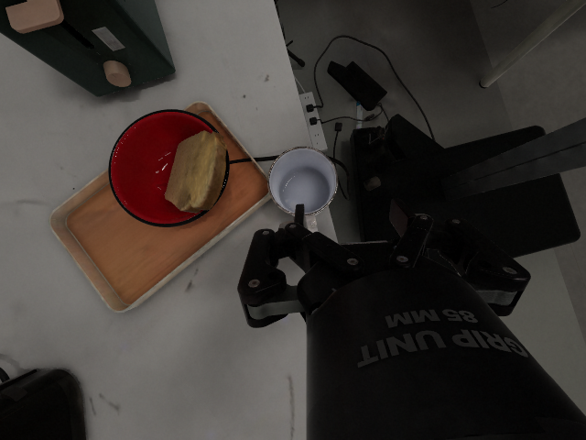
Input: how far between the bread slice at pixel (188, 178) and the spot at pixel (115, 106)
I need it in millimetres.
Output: 230
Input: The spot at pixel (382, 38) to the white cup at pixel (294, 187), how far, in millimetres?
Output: 987
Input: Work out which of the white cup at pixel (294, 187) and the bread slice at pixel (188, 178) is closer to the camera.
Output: bread slice
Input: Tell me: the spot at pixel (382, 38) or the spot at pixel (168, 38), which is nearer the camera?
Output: spot at pixel (168, 38)
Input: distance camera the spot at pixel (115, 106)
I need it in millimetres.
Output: 389
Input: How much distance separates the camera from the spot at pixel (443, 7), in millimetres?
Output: 885
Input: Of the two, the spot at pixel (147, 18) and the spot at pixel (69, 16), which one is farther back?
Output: spot at pixel (147, 18)
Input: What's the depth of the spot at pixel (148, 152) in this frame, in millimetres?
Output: 342
